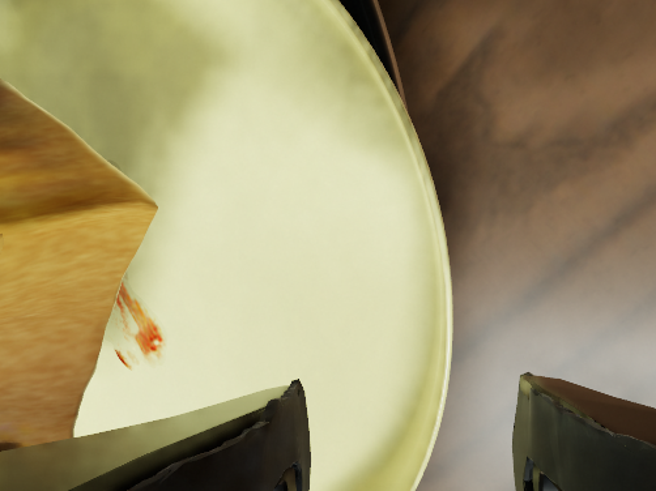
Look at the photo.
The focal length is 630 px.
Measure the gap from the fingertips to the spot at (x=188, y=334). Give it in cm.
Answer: 10.4 cm.
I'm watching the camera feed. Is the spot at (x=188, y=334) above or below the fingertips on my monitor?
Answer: Above.
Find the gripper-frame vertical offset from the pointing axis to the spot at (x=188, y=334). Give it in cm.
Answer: Down by 2.0 cm.
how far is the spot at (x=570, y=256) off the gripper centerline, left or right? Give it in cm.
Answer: Right by 4.0 cm.
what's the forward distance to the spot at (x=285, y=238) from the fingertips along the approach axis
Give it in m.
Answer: 0.071 m.
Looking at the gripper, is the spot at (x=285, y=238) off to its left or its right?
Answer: Left.
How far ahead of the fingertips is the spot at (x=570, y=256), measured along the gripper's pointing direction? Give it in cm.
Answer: 7.9 cm.
